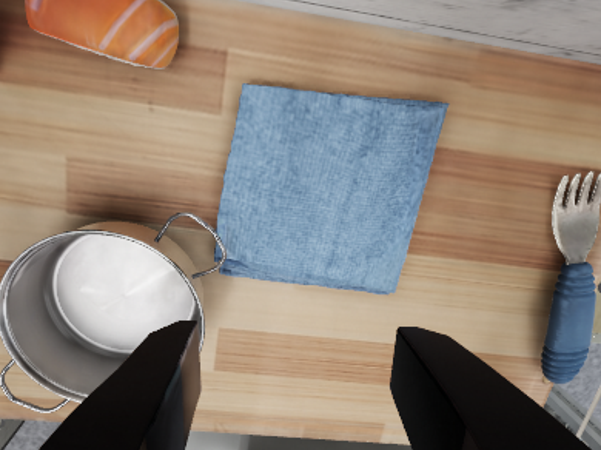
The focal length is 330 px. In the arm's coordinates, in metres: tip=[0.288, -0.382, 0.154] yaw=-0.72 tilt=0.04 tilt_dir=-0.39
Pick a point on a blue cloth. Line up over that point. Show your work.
Blue cloth: at (352, 182)
Going straight down, the gripper lands at: (276, 238)
Gap right in the picture ≈ 0.039 m
Gap up in the picture ≈ 0.030 m
Picture right, in the arm's axes = (cos(yaw), sin(yaw)) = (cos(-0.72), sin(-0.72)) = (0.752, -0.659)
Picture up, in the arm's axes = (-sin(yaw), cos(yaw)) = (0.659, 0.752)
Move = gap right × picture right + gap up × picture up = 0.039 × (0.752, -0.659) + 0.030 × (0.659, 0.752) = (0.049, -0.003) m
Goal = tip + move = (0.288, -0.382) + (0.049, -0.003) = (0.337, -0.385) m
Length of the move = √(0.049² + (-0.003)²) = 0.049 m
Lined up already (within 0.02 m)? 0.049 ≥ 0.02, so no
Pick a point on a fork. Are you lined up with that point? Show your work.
Fork: at (577, 284)
Going straight down, the gripper lands at: (276, 238)
Gap right in the picture ≈ 0.168 m
Gap up in the picture ≈ -0.027 m
Picture right, in the arm's axes = (cos(yaw), sin(yaw)) = (cos(-0.72), sin(-0.72)) = (0.752, -0.659)
Picture up, in the arm's axes = (-sin(yaw), cos(yaw)) = (0.659, 0.752)
Move = gap right × picture right + gap up × picture up = 0.168 × (0.752, -0.659) + (-0.027) × (0.659, 0.752) = (0.109, -0.131) m
Goal = tip + move = (0.288, -0.382) + (0.109, -0.131) = (0.397, -0.513) m
Length of the move = √(0.109² + (-0.131)²) = 0.170 m
Lined up (within 0.02 m)? 0.170 ≥ 0.02, so no
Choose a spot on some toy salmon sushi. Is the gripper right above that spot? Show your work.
Toy salmon sushi: at (131, 13)
Going straight down, the gripper lands at: (276, 238)
Gap right in the picture ≈ -0.059 m
Gap up in the picture ≈ 0.102 m
Picture right, in the arm's axes = (cos(yaw), sin(yaw)) = (cos(-0.72), sin(-0.72)) = (0.752, -0.659)
Picture up, in the arm's axes = (-sin(yaw), cos(yaw)) = (0.659, 0.752)
Move = gap right × picture right + gap up × picture up = -0.059 × (0.752, -0.659) + 0.102 × (0.659, 0.752) = (0.023, 0.116) m
Goal = tip + move = (0.288, -0.382) + (0.023, 0.116) = (0.311, -0.266) m
Length of the move = √(0.023² + 0.116²) = 0.118 m
Lined up (within 0.02 m)? 0.118 ≥ 0.02, so no
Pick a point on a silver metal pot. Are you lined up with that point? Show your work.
Silver metal pot: at (59, 335)
Going straight down, the gripper lands at: (276, 238)
Gap right in the picture ≈ -0.123 m
Gap up in the picture ≈ -0.056 m
Picture right, in the arm's axes = (cos(yaw), sin(yaw)) = (cos(-0.72), sin(-0.72)) = (0.752, -0.659)
Picture up, in the arm's axes = (-sin(yaw), cos(yaw)) = (0.659, 0.752)
Move = gap right × picture right + gap up × picture up = -0.123 × (0.752, -0.659) + (-0.056) × (0.659, 0.752) = (-0.129, 0.039) m
Goal = tip + move = (0.288, -0.382) + (-0.129, 0.039) = (0.159, -0.343) m
Length of the move = √((-0.129)² + 0.039²) = 0.135 m
Lined up (within 0.02 m)? 0.135 ≥ 0.02, so no
